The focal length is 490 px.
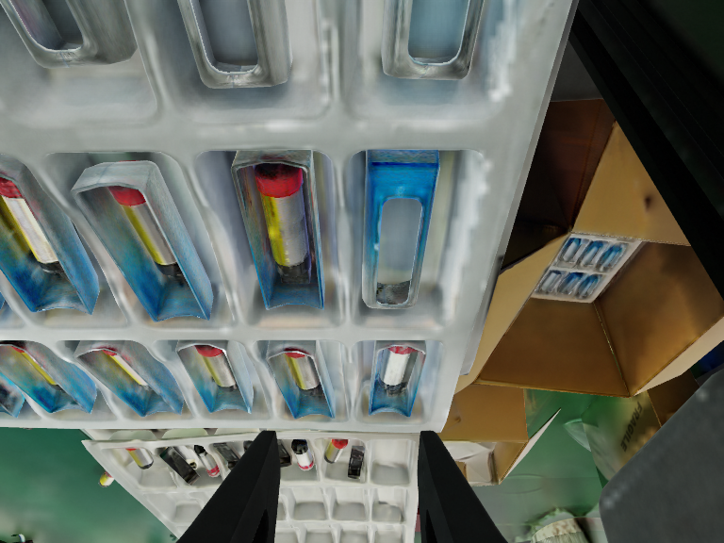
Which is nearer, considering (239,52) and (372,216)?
(239,52)

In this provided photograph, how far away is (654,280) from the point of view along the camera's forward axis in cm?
109.6

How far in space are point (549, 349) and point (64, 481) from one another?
101.5 cm

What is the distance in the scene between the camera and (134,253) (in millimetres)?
208

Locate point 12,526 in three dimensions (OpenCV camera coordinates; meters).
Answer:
(-0.594, 0.433, 0.840)

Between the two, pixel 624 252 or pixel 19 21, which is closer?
pixel 19 21

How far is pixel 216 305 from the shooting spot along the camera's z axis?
239 mm

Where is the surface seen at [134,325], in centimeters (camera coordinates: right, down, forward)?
(-10.7, 2.5, 23.2)

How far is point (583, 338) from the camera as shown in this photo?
123.6 centimetres

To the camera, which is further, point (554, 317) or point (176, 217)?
point (554, 317)

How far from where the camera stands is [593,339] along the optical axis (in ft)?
4.06

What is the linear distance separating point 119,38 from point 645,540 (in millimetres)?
291

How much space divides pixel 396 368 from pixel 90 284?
6.27 inches

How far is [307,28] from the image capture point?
148 millimetres

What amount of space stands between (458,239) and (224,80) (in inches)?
4.20

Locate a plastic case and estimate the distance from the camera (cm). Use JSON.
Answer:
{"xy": [423, 166], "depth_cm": 17.0}

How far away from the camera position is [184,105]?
14.8 cm

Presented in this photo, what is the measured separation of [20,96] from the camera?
14.8 centimetres
